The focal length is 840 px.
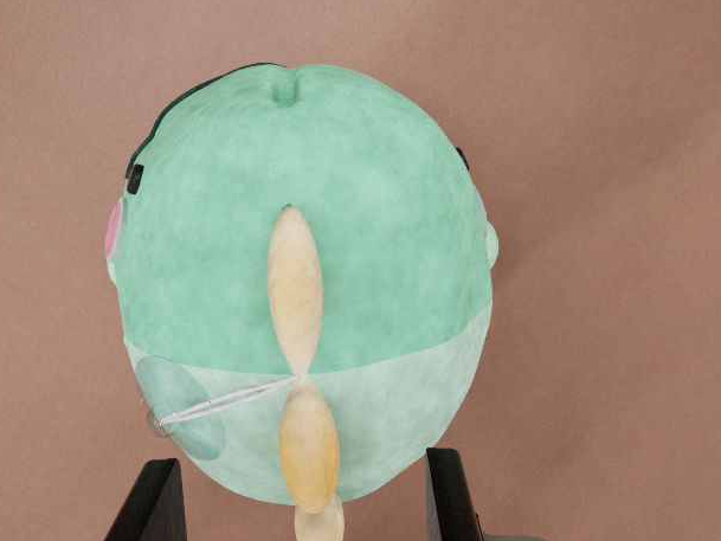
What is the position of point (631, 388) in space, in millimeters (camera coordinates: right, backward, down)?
(124, -390, 54)

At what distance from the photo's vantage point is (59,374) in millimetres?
386

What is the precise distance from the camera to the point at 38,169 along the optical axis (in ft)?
1.191

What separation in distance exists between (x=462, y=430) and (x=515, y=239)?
0.305ft

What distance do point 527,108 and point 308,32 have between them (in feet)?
0.320

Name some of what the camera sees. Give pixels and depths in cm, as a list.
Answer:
- green dinosaur plush [269, 249]: 18.4 cm

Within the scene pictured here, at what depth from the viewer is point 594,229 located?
37.1 cm

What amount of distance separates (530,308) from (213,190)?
224 millimetres

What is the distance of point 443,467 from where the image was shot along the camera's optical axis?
151 mm

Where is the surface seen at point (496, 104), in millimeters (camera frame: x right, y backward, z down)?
(58, -358, -70)

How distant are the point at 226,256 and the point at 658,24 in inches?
9.62

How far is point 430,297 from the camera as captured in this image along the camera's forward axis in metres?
0.199

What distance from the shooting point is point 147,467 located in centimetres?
15.6

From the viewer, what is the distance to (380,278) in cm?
19.0

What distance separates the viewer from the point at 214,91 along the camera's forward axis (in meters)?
0.208

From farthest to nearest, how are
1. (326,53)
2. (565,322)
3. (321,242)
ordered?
(565,322) → (326,53) → (321,242)

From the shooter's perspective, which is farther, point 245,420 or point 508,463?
point 508,463

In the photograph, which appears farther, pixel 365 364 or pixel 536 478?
pixel 536 478
